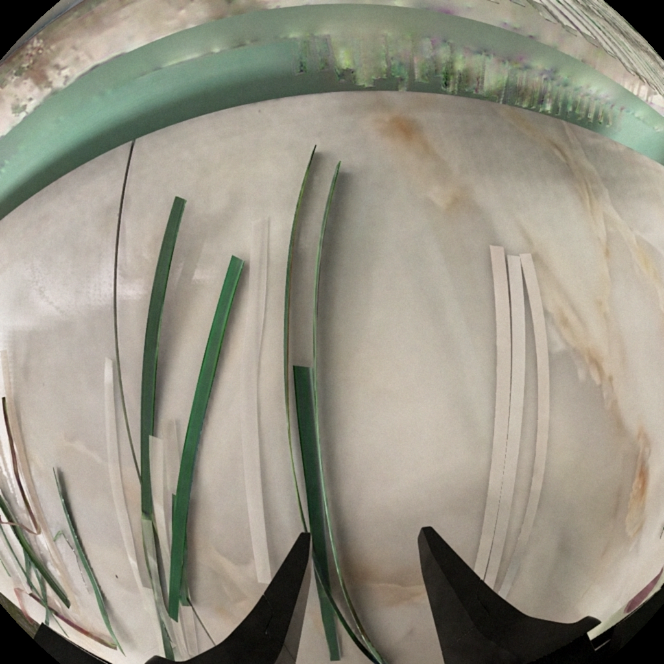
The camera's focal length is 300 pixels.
How far is it, along the gripper's heading, from the fingertips to the spot at (80, 436) (centimeters)?
Answer:
Approx. 4.6 cm.
How much should the hand move in the plane at right angles to the fingers to point right at the white strip at (504, 359) (centimeters)?
Answer:
Approximately 8.1 cm right and 5.2 cm up.
How far ahead, along the approach direction, is the white strip at (504, 359) from the gripper fingers (centimeters)?
Answer:
Approx. 6.2 cm.
What is the two-direction offset between the gripper axis and the spot at (53, 357) (centimeters)?
Answer:
It needs 21.7 cm left and 4.8 cm up.
Quick one: lateral offset from the jaws to the spot at (80, 436) (centimeters)?
Answer:
18.9 cm left, roughly.
How far left/right must the TCP travel to sit in line with the spot at (121, 463) (centimeters)?
Answer:
14.9 cm left, roughly.
How far forward along the tool axis does the spot at (53, 357) sit relative to the gripper's fingertips (centimeters)?
Answer:
Something like 6.4 cm.
